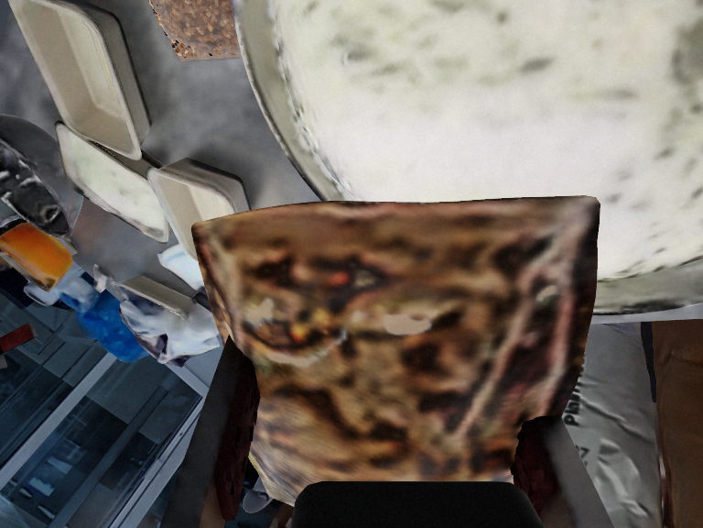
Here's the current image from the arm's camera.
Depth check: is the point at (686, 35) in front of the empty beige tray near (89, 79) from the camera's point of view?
Yes.
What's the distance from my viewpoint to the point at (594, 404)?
Approx. 759mm.
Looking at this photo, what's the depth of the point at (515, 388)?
Approx. 97mm.
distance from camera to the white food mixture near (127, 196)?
Approx. 676mm.
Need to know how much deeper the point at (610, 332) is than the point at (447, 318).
Approx. 733mm.
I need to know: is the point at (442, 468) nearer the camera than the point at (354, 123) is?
Yes.
